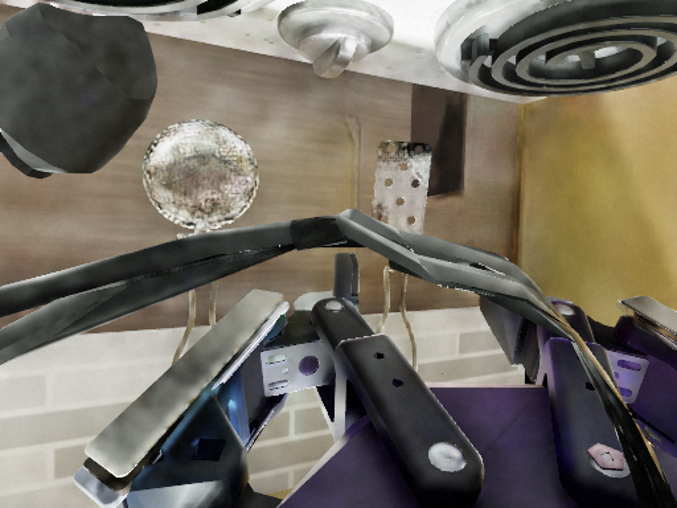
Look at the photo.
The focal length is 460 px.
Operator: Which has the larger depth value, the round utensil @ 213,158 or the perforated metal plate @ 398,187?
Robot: The perforated metal plate.
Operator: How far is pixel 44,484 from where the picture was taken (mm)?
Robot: Approximately 200 millimetres.
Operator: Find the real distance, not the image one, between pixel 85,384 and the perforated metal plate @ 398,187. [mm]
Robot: Approximately 170 millimetres.
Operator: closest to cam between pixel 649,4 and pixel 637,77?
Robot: Pixel 649,4.
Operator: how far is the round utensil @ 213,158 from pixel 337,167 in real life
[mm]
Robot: Approximately 105 millimetres.
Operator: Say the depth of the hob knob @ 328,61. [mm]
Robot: Approximately 215 millimetres.
